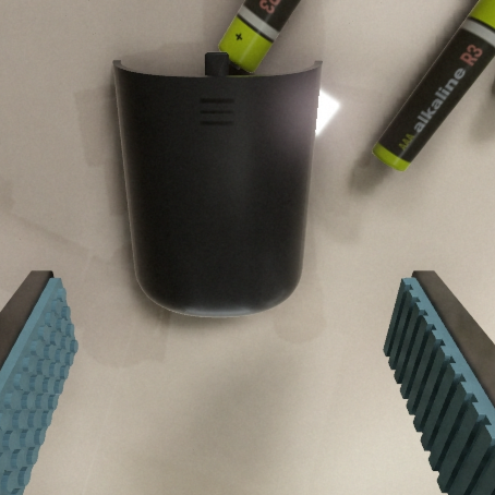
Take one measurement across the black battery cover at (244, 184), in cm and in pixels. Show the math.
Real span ≈ 4.8 cm
Edges: (125, 184), (310, 184)
Span in pixels = 310 - 125 = 185 px
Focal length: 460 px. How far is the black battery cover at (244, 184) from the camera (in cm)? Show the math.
Distance from the camera = focal length · real span / span in pixels = 460 · 4.8 / 185 = 11.9 cm
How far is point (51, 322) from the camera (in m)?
0.094
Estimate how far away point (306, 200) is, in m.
0.124
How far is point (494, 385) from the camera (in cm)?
7.5
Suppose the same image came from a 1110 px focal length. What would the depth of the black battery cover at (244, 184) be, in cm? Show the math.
Distance from the camera = focal length · real span / span in pixels = 1110 · 4.8 / 185 = 28.8 cm
